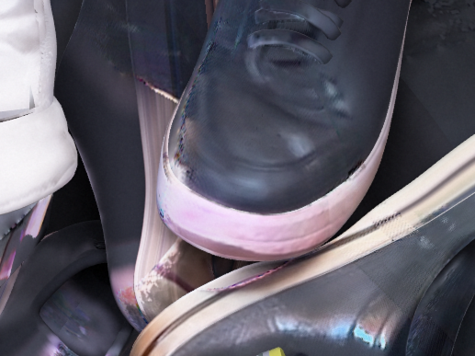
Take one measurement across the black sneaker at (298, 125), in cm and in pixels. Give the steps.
Actual size ≈ 10.0 cm
Endpoints: (176, 105), (386, 140)
Size in pixels = √((386 − 176)² + (140 − 105)²) = 213 px
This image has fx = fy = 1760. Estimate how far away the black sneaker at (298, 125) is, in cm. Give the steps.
Depth = focal length × actual size ÷ size in pixels = 1760 × 10.0 ÷ 213 = 82.6 cm
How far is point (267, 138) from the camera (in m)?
0.78
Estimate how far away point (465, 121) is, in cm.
86.9
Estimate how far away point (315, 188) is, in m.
0.79
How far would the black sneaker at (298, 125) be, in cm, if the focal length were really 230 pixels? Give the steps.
Depth = focal length × actual size ÷ size in pixels = 230 × 10.0 ÷ 213 = 10.8 cm
